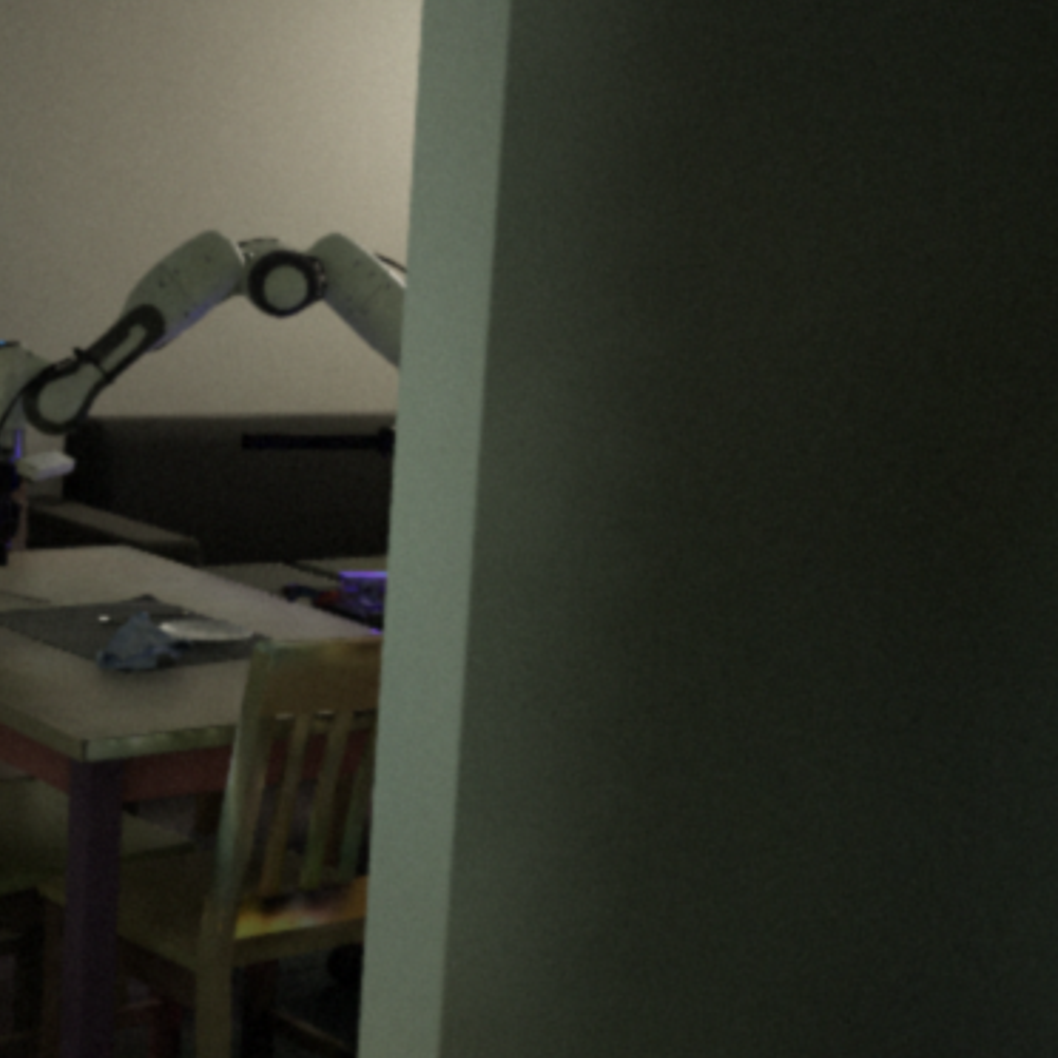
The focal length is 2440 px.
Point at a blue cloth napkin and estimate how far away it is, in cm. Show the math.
Location: (135, 635)
Edge pixels: (110, 639), (187, 639)
Apparent span = 187 − 110 = 77 px
True span ≈ 11.6 cm
Depth = focal length × true span ÷ apparent span = 2440 × 11.6 ÷ 77 = 367.6 cm
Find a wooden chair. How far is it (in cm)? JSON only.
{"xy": [18, 837], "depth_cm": 364.9}
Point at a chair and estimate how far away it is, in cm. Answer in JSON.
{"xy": [191, 959], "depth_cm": 317.2}
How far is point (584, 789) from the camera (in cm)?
222.6
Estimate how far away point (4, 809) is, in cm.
379.1
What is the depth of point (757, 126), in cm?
219.4
